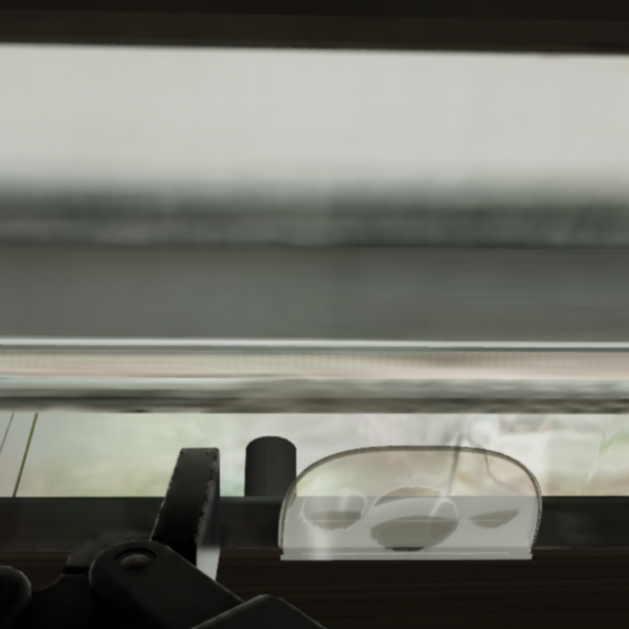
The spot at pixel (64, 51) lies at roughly 28.8 cm from the camera.
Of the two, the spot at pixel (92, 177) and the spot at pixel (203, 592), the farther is the spot at pixel (92, 177).
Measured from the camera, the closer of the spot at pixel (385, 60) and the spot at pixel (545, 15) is the spot at pixel (385, 60).
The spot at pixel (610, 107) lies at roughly 31.0 cm from the camera.
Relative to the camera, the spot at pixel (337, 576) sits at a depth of 17.4 cm.
